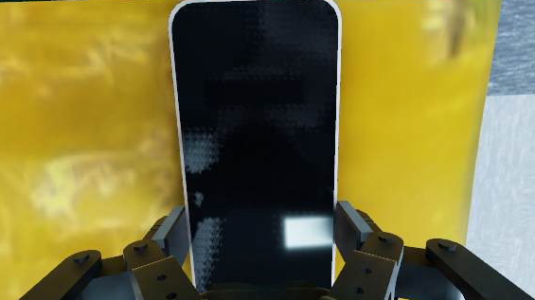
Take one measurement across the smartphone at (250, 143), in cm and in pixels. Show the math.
True size ≈ 7.4 cm
Opposite edges: (179, 145), (338, 141)
Size in the image = √((338 − 179)² + (145 − 141)²) = 159 px
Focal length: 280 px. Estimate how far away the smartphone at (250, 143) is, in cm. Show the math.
Depth = focal length × true size / size in the image = 280 × 7.4 / 159 = 13.0 cm
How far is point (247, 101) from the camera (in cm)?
12.6
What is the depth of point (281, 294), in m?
0.078
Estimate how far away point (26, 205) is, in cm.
16.5
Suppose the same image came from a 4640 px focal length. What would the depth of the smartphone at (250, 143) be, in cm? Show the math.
Depth = focal length × true size / size in the image = 4640 × 7.4 / 159 = 215.9 cm
